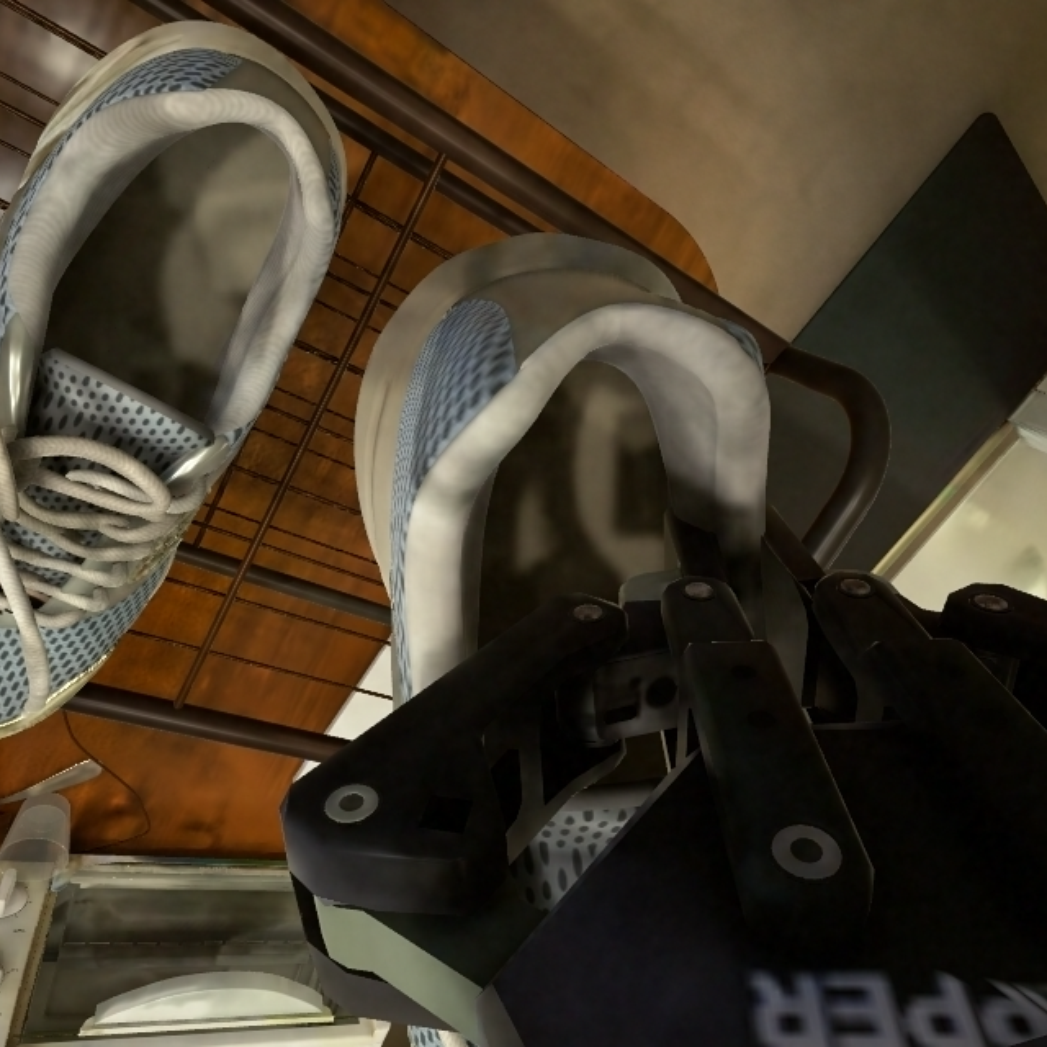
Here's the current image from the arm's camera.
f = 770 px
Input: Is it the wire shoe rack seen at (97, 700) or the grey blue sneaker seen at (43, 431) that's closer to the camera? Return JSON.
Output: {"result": "grey blue sneaker"}
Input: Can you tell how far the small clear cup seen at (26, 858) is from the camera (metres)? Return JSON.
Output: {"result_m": 0.680}
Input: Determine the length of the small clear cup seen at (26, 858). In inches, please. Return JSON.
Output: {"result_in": 2.8}
